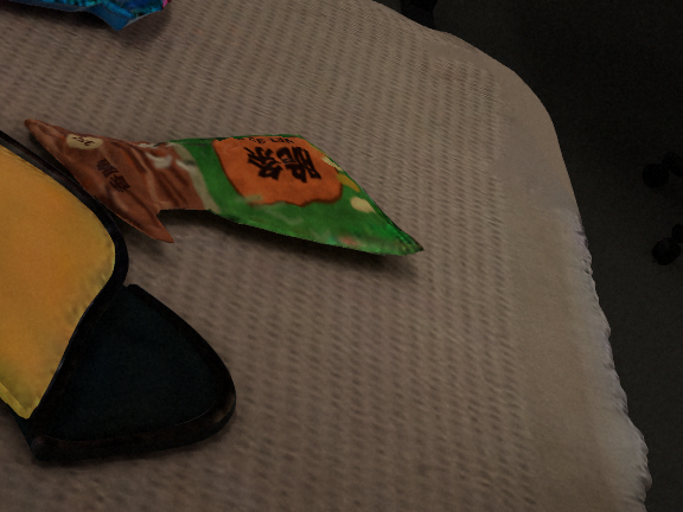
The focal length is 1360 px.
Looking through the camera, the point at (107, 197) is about 70.0 cm away.
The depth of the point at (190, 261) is 71.2 cm.
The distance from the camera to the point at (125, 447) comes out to 56.8 cm.
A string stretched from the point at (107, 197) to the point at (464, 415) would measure 21.6 cm.
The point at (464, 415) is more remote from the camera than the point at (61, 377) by 13.4 cm.
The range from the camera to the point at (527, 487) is 67.8 cm.
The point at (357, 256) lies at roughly 78.9 cm from the camera.
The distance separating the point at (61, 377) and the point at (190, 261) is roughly 15.3 cm.
